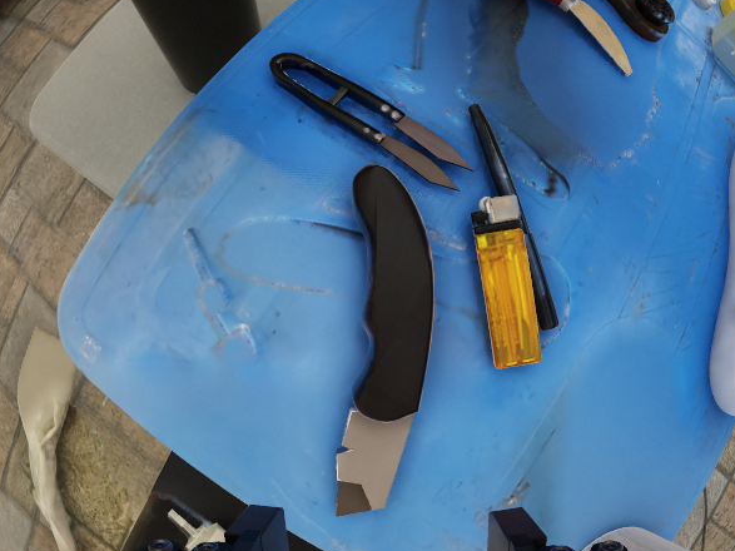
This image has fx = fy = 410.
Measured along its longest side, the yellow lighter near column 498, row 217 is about 8.1 cm.
